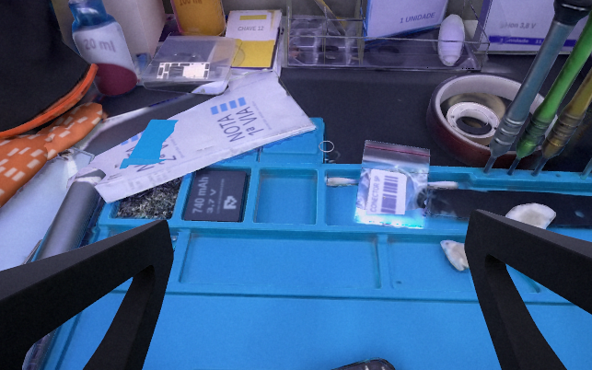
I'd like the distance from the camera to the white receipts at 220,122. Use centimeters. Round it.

Approx. 29cm

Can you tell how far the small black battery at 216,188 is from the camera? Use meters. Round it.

Approx. 0.26m

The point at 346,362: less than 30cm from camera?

Yes

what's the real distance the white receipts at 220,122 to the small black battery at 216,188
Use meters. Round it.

Approx. 0.06m

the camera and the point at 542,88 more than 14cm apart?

Yes

